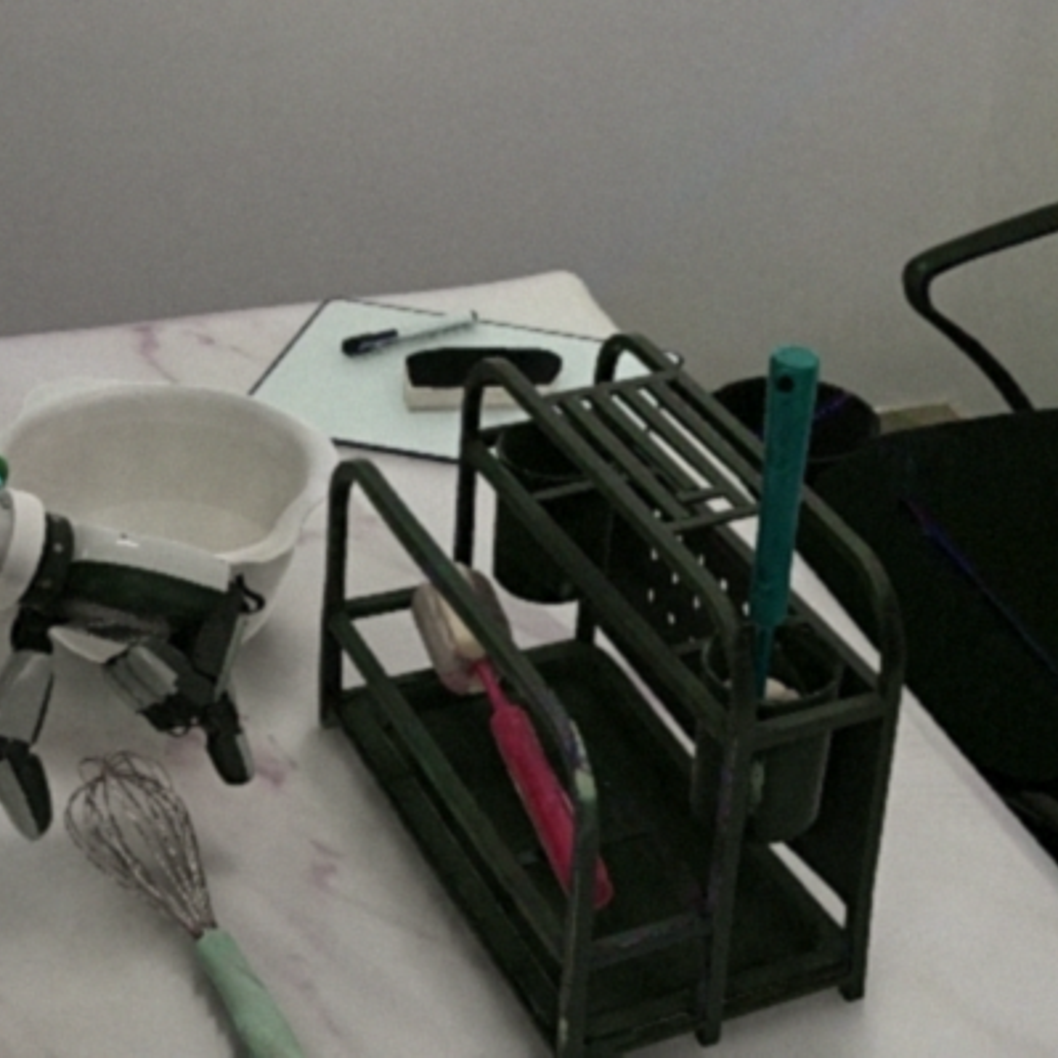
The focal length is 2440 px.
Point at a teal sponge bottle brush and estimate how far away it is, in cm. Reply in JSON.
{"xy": [770, 574], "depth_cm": 120.5}
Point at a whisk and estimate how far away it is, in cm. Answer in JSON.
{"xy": [247, 1011], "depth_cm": 123.7}
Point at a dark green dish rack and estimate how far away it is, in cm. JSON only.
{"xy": [438, 759], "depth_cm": 133.5}
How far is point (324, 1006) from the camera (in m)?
1.280
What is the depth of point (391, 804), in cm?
140.4
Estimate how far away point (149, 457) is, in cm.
157.5
